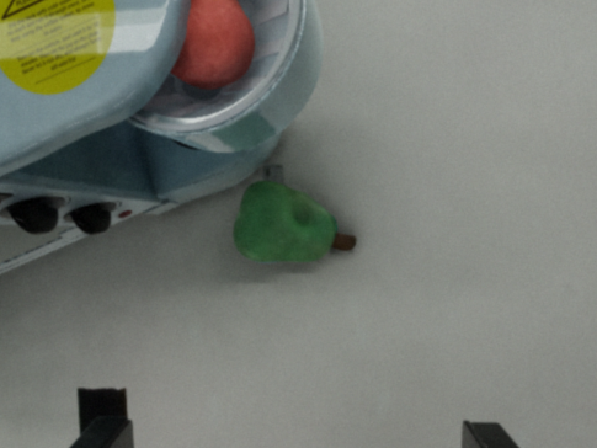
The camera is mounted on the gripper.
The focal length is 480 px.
depth from camera for the green toy pear at 262,213 347 mm
What's the depth of the toy fruit at 208,42 in this frame? 220 mm
For this image, determine the depth of the surface at 169,303. 431 mm
I need the actual distance from the toy fruit at 208,42 to the green toy pear at 262,213, not the on-screen one. 149 mm
From the camera, how far is the surface at 142,444? 433 mm
checking depth order, the surface at 352,326 or the surface at 78,241 nearer the camera? the surface at 352,326
Which object lies further away from the lens, the surface at 374,428 or the surface at 67,316? the surface at 67,316
